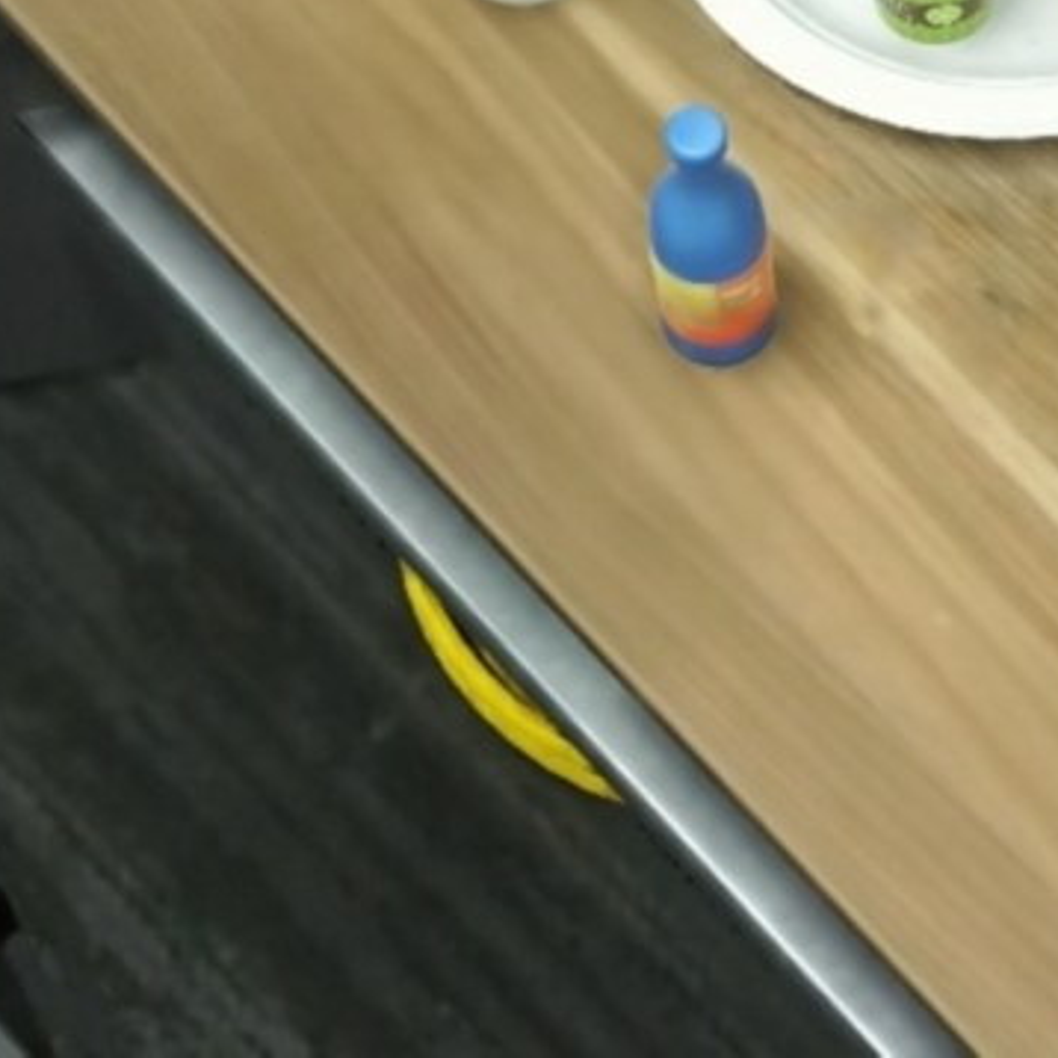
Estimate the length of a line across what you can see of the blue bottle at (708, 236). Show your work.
True size ≈ 3.2 cm
Opposite edges: (650, 244), (768, 228)
Size in pixels = √((768 − 650)² + (244 − 228)²) = 119 px
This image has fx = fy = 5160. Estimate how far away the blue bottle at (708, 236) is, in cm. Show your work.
Distance = focal length × true size ÷ size in pixels = 5160 × 3.2 ÷ 119 = 138.8 cm
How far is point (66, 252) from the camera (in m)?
2.56
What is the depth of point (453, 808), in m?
2.54
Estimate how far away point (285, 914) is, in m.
2.52
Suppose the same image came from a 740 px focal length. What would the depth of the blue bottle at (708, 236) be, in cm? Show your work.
Distance = focal length × true size ÷ size in pixels = 740 × 3.2 ÷ 119 = 19.9 cm
